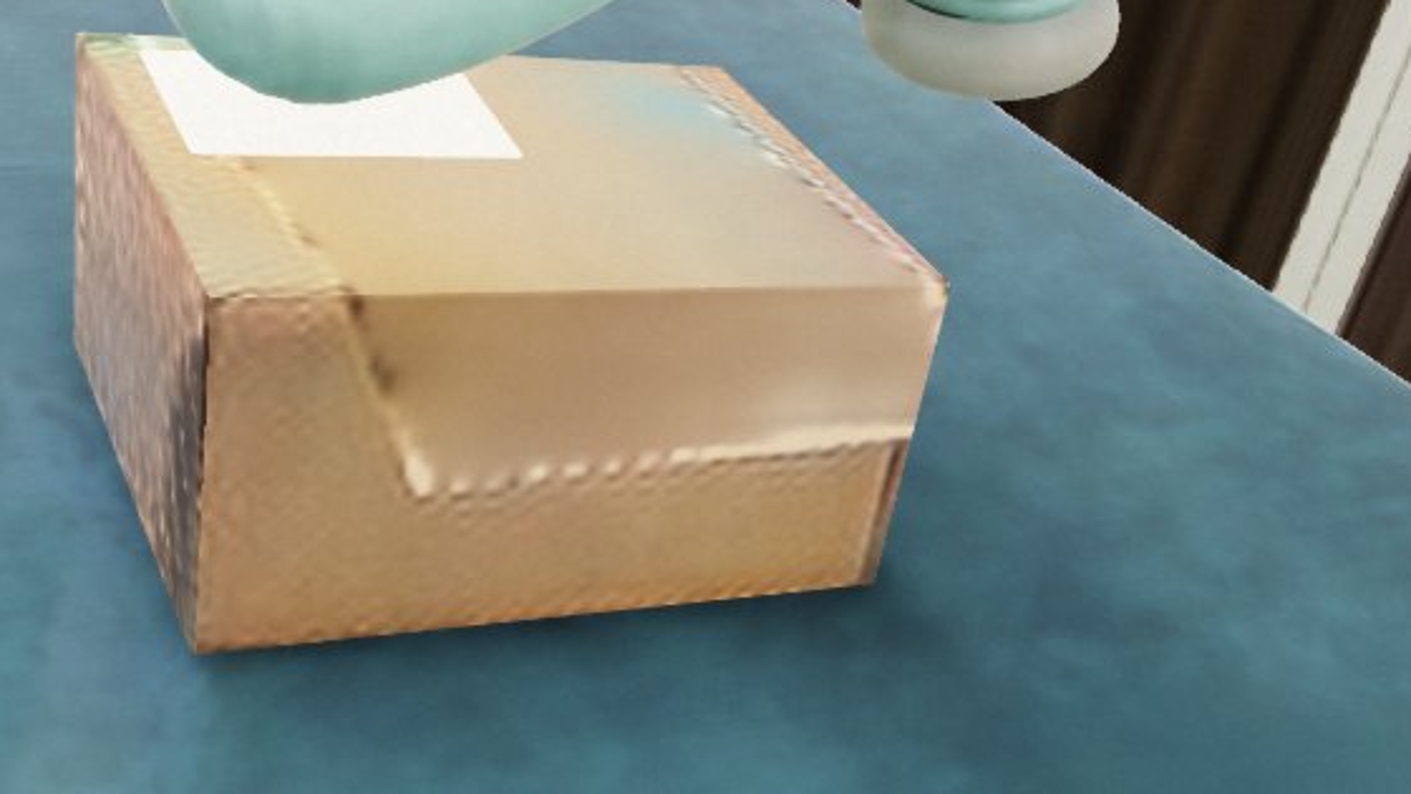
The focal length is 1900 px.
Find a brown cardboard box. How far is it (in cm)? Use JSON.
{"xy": [396, 384], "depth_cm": 26.6}
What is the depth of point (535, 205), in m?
0.292
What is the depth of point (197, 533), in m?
0.265
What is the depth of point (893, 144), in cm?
51.3
